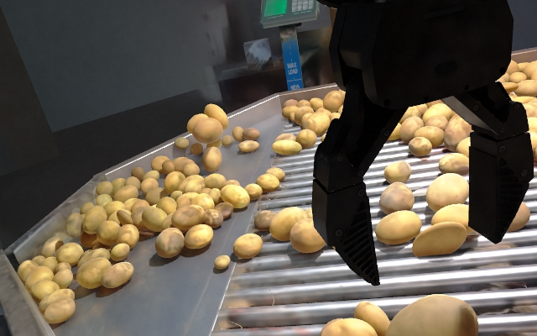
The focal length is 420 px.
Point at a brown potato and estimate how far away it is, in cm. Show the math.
Pixel: (397, 201)
Edge pixels: (379, 201), (412, 194)
Size in the image = sqrt((412 - 379)^2 + (201 - 194)^2) = 34 px
True size ≈ 4.4 cm
Depth = focal length * true size / size in the image = 420 * 4.4 / 34 = 54.4 cm
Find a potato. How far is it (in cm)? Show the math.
Pixel: (398, 232)
Edge pixels: (375, 235), (421, 220)
Size in the image = sqrt((421 - 375)^2 + (235 - 220)^2) = 48 px
True size ≈ 5.9 cm
Depth = focal length * true size / size in the image = 420 * 5.9 / 48 = 51.6 cm
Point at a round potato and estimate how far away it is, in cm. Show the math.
Pixel: (251, 249)
Edge pixels: (233, 246), (262, 246)
Size in the image = 262 - 233 = 29 px
True size ≈ 3.8 cm
Depth = focal length * true size / size in the image = 420 * 3.8 / 29 = 55.0 cm
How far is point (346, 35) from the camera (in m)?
0.231
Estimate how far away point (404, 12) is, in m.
0.198
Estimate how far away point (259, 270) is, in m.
0.531
